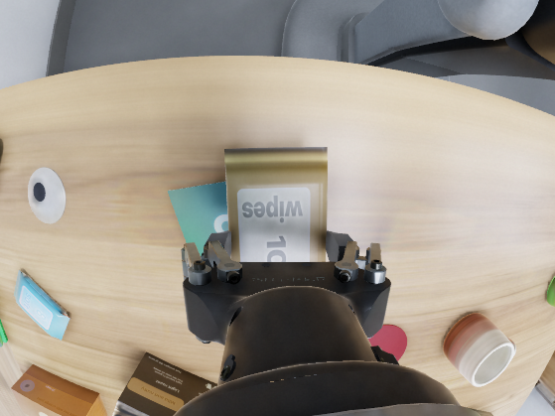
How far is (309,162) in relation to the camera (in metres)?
0.209

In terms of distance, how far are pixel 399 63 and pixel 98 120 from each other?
0.534 metres

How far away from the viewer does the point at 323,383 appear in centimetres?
3.7

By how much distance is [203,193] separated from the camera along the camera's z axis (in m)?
0.269

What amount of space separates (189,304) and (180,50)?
109.0cm

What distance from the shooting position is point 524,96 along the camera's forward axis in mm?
1004

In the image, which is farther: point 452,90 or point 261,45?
point 261,45

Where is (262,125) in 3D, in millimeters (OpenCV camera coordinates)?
(-14, -78, 262)

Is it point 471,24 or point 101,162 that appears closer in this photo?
point 471,24

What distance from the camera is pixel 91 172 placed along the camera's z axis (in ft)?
0.863

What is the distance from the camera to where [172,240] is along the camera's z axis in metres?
0.282

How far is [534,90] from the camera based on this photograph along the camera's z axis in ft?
3.270

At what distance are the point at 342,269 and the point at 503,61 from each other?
0.365 metres

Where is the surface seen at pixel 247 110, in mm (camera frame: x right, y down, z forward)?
(-28, -92, 258)

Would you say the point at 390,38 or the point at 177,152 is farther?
the point at 390,38

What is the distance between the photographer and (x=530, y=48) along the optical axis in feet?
0.623

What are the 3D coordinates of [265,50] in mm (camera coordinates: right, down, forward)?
(-42, -583, 946)

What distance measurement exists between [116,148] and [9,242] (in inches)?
9.45

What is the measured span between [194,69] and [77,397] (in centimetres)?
49.8

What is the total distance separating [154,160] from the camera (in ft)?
0.867

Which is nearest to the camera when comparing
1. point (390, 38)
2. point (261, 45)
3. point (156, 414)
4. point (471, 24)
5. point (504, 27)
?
point (504, 27)

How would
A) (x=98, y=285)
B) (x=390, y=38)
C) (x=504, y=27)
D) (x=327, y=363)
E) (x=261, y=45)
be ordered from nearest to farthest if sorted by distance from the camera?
(x=327, y=363), (x=504, y=27), (x=98, y=285), (x=390, y=38), (x=261, y=45)

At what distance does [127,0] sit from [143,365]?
51.16 inches
